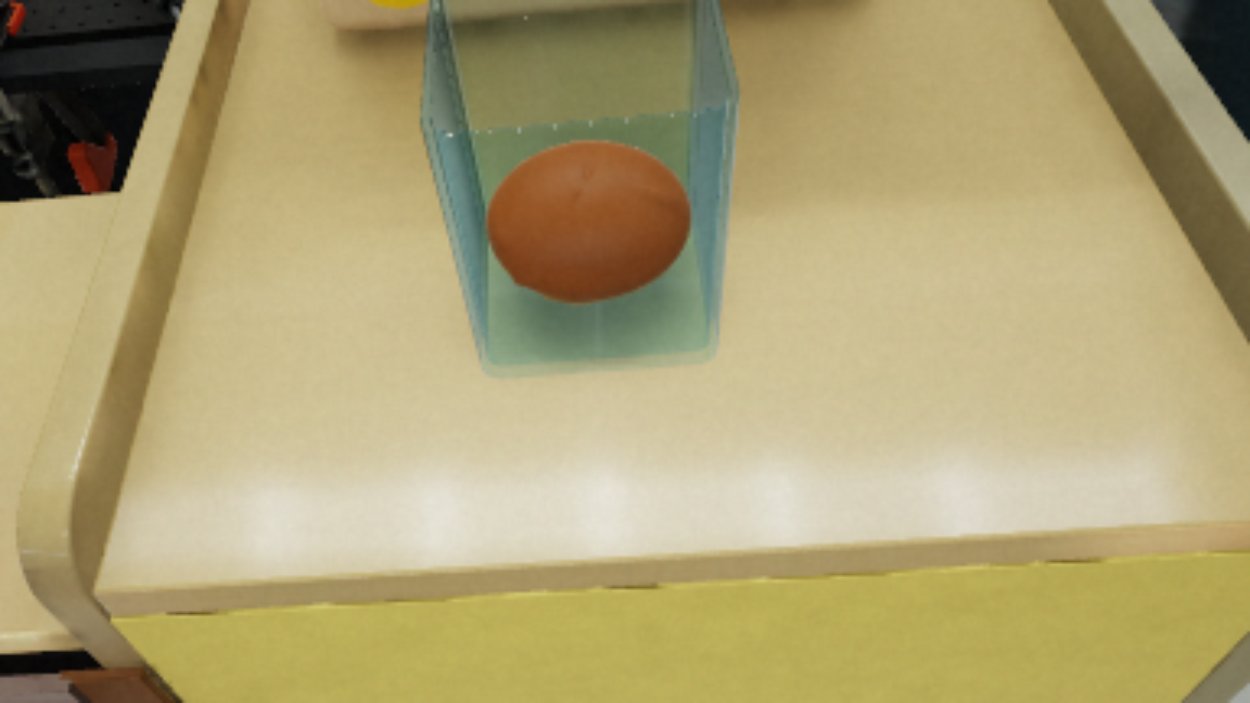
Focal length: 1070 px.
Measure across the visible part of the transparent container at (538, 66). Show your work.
Actual span: about 5.8 cm
Edge pixels: (432, 177), (735, 147)
Span in pixels = sqrt((735 - 432)^2 + (177 - 147)^2) = 304 px
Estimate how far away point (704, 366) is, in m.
0.252
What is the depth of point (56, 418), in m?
0.239
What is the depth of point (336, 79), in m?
0.340
